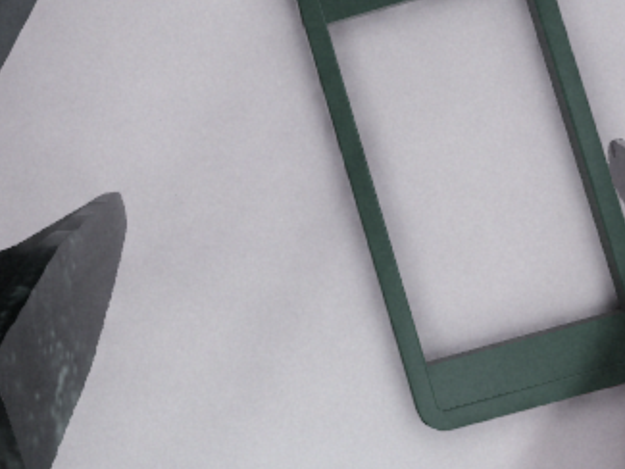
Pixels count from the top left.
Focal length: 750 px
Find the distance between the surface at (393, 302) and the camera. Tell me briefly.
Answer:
It's about 0.235 metres away.
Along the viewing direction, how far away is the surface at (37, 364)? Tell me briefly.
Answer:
Maybe 0.094 metres.
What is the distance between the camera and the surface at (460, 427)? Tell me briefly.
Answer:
Its depth is about 0.238 metres.
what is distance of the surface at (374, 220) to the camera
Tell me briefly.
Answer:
Roughly 0.233 metres from the viewpoint.
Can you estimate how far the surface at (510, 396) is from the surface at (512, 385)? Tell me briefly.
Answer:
It's about 0.003 metres.
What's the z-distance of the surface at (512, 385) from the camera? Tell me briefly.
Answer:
About 0.237 metres.
